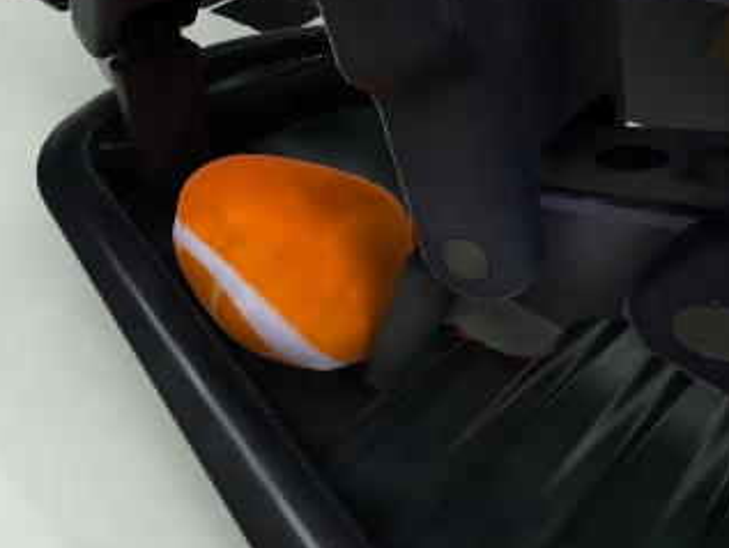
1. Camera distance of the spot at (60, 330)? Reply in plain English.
I'd estimate 9.7 cm.
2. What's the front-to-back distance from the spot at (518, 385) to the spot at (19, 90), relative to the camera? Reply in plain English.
2.3 cm more distance.
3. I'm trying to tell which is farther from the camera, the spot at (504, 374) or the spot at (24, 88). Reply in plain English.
The spot at (24, 88) is farther.
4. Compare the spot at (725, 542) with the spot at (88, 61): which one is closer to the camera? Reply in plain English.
The spot at (725, 542), it seems.
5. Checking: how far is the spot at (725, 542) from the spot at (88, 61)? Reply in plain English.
About 25.9 cm.
